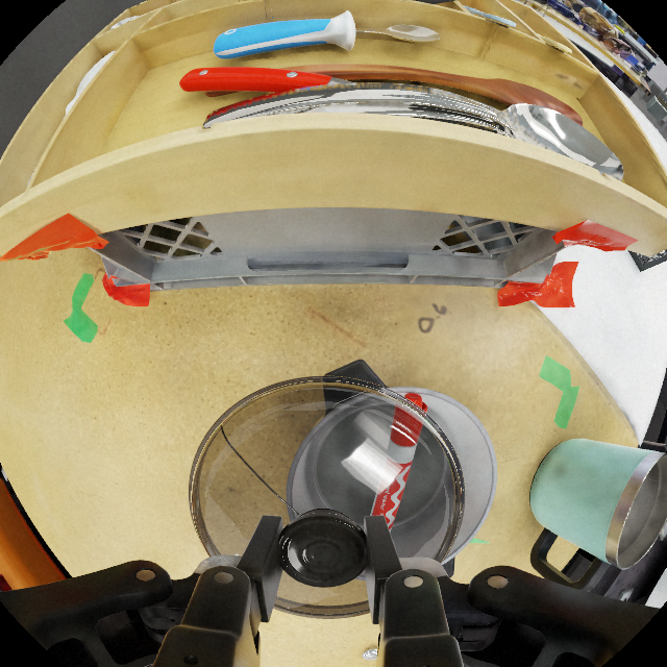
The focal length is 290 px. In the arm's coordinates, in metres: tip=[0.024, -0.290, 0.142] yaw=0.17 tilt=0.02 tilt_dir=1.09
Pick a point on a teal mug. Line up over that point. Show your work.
Teal mug: pixel (598, 505)
Going straight down, the gripper lands at: (327, 463)
Error right in the image ≈ 0.180 m
Error up in the image ≈ -0.035 m
Image right, in the arm's axes = (cos(yaw), sin(yaw)) = (cos(0.17), sin(0.17)) = (0.986, 0.169)
Image up, in the arm's axes = (-sin(yaw), cos(yaw)) = (-0.169, 0.986)
Move = error right × image right + error up × image up = 0.180 × (0.986, 0.169) + (-0.035) × (-0.169, 0.986) = (0.183, -0.004) m
Target = tip + move = (0.024, -0.290) + (0.183, -0.004) = (0.207, -0.294) m
Distance to move = √(0.183² + (-0.004)²) = 0.183 m
Lined up before the move (within 0.02 m)? 0.183 ≥ 0.02, so no
